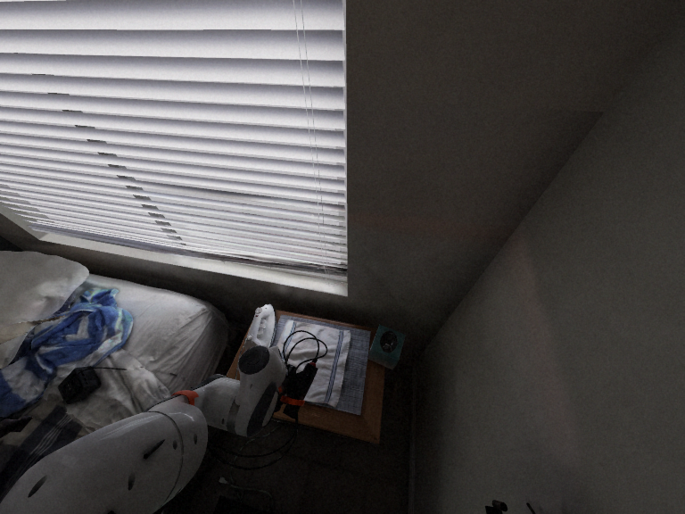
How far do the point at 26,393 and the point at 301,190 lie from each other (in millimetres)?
1298

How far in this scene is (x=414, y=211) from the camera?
2.112 feet

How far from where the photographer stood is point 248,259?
1.091m

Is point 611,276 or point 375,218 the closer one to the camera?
point 611,276

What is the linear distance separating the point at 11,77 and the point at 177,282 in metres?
0.989

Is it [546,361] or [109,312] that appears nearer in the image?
[546,361]

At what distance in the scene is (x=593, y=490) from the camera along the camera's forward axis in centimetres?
32.4

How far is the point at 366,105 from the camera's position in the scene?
47.4 cm

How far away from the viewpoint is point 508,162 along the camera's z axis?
1.631ft

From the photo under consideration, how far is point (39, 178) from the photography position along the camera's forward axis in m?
0.954

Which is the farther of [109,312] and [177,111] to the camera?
[109,312]

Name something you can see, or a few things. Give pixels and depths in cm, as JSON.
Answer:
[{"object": "tissue box", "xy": [392, 345], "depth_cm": 91.7}, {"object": "black box", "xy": [82, 387], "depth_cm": 86.6}, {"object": "grey woven placemat", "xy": [358, 373], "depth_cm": 96.8}]

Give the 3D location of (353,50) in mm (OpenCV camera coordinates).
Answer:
(20, -367, 413)

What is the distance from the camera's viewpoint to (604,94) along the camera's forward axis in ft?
1.267

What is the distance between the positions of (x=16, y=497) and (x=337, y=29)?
719 millimetres

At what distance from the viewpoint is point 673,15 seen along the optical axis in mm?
314

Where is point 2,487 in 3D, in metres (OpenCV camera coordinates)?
(-1.068, 0.724, 0.730)

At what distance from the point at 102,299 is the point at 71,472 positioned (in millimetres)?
1355
